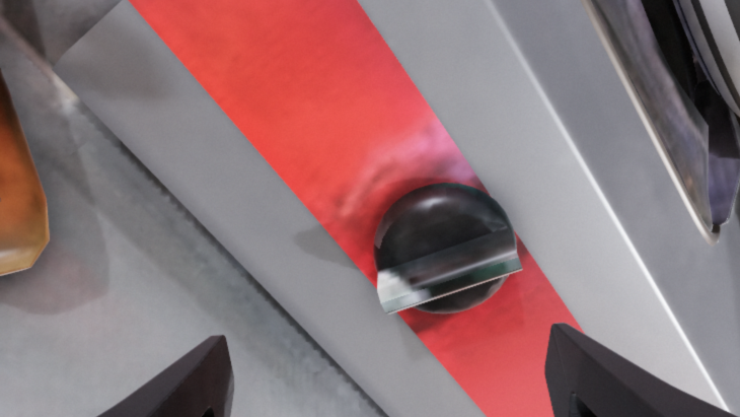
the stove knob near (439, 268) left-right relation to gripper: right
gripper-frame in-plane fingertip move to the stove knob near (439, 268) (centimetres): 1.8 right, 1.6 down
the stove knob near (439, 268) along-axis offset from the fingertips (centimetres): 5.5
